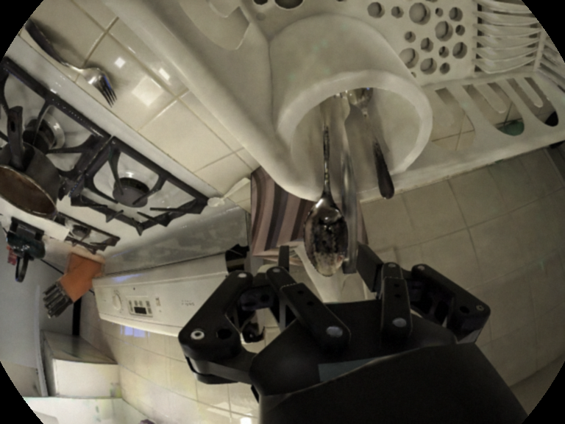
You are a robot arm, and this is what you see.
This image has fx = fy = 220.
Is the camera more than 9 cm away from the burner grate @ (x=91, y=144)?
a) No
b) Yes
b) Yes
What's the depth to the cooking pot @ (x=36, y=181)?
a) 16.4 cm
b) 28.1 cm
a) 16.4 cm
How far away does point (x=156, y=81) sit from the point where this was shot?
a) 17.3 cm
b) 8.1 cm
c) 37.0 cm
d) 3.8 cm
a) 17.3 cm
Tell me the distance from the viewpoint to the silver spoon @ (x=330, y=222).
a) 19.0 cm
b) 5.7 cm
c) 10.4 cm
a) 19.0 cm
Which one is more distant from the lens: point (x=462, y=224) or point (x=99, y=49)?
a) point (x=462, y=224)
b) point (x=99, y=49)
a) point (x=462, y=224)
